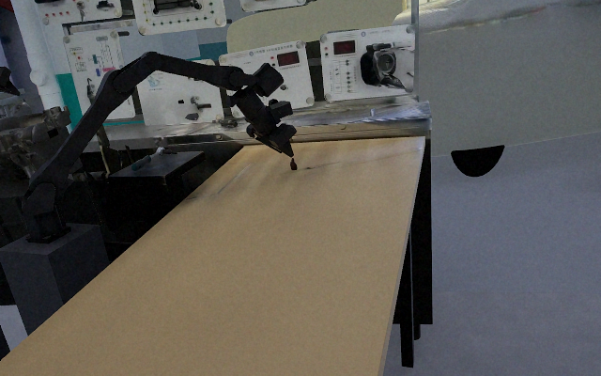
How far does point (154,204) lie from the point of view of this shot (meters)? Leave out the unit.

1.09

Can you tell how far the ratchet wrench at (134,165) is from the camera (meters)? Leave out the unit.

1.09

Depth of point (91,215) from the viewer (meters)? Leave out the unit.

1.35

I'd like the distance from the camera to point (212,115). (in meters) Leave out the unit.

1.76

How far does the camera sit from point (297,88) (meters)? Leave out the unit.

1.67

